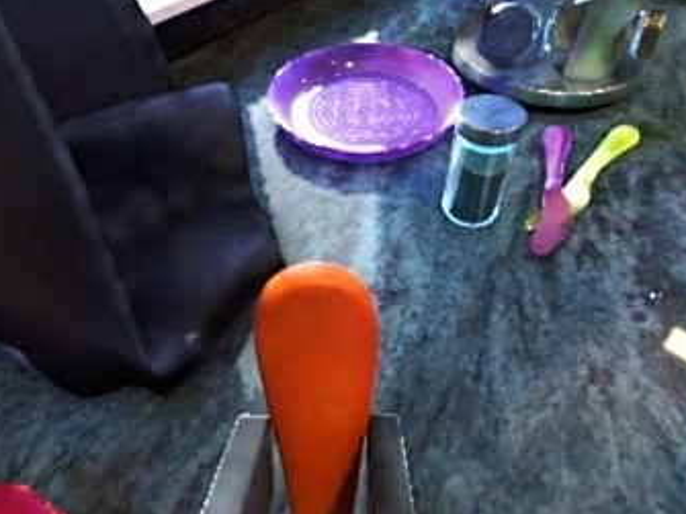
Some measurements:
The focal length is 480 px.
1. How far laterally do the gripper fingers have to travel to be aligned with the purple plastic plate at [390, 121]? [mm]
right: 47 millimeters
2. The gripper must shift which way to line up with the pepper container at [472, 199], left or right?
right
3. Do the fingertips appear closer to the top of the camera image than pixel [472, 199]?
no
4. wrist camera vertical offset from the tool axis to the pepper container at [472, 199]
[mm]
up: 13 millimeters
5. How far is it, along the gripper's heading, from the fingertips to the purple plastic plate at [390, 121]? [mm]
382 millimeters
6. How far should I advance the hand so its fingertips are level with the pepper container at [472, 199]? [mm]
251 millimeters
